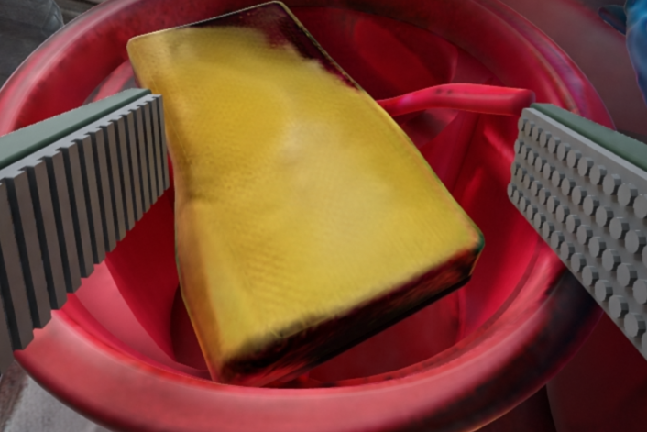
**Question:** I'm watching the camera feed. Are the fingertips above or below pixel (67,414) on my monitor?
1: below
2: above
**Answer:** 2: above

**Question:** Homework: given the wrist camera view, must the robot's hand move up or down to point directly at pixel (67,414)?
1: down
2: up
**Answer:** 1: down

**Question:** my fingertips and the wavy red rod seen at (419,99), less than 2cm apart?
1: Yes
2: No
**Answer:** 2: No

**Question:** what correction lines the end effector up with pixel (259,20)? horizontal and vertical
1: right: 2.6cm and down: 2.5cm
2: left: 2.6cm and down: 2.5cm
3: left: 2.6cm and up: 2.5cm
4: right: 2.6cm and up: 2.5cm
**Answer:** 3: left: 2.6cm and up: 2.5cm

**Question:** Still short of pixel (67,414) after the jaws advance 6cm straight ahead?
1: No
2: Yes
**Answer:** 1: No

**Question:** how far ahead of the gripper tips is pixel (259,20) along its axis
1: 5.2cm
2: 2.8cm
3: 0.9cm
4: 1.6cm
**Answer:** 1: 5.2cm

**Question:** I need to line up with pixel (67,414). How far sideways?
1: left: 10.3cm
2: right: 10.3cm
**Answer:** 1: left: 10.3cm

